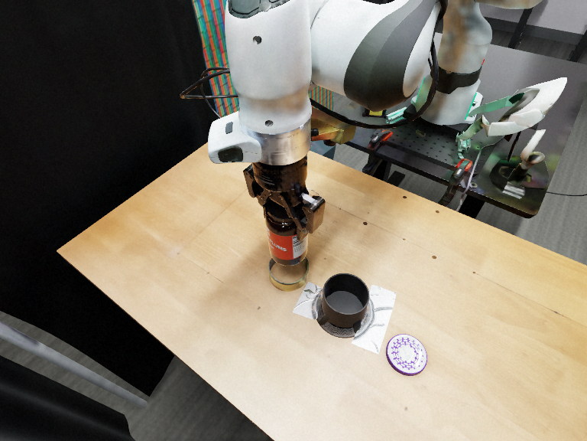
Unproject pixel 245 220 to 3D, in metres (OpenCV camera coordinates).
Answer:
(-0.110, -0.001, 0.767)

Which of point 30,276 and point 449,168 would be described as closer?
point 30,276

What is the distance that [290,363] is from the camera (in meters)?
0.56

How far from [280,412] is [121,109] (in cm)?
75.7

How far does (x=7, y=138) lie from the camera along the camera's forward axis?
623 millimetres

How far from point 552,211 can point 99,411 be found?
233.7cm

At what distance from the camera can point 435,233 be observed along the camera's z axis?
28.62 inches

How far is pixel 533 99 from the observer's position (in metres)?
0.72

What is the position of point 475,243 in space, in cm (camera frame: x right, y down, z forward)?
(38.5, 4.9, 70.5)

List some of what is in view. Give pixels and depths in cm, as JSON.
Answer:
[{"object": "hollow ring", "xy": [276, 282], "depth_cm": 63.5}, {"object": "dark cylindrical holder", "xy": [342, 307], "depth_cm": 61.8}]

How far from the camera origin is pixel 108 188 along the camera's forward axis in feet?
2.79

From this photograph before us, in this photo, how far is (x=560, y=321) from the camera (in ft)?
1.94

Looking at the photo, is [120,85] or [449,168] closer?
[120,85]

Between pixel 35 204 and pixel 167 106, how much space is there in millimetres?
433

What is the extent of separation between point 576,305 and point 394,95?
571 mm

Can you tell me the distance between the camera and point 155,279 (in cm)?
67.3

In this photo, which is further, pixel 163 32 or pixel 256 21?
pixel 163 32

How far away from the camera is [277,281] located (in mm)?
631
